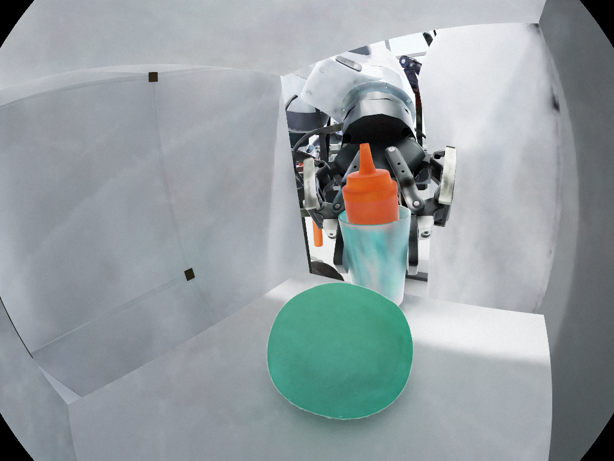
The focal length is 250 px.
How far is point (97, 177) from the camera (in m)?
0.111
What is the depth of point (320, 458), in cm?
7.5
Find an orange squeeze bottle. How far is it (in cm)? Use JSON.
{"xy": [370, 205], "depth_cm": 13.6}
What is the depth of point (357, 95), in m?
0.233
